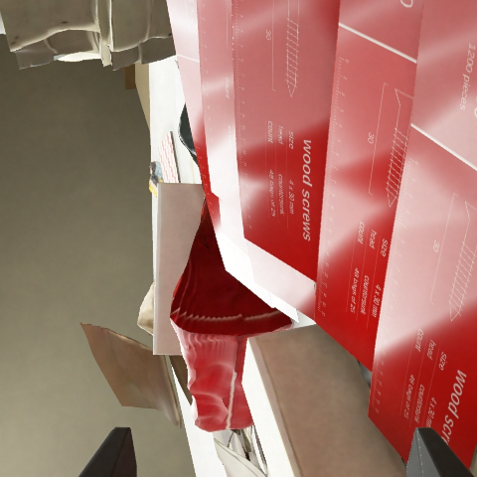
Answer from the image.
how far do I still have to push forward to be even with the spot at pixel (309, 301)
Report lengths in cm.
31.9 centimeters
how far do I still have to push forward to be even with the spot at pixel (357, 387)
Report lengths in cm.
28.4 centimeters
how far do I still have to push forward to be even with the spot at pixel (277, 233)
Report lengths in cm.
33.2 centimeters
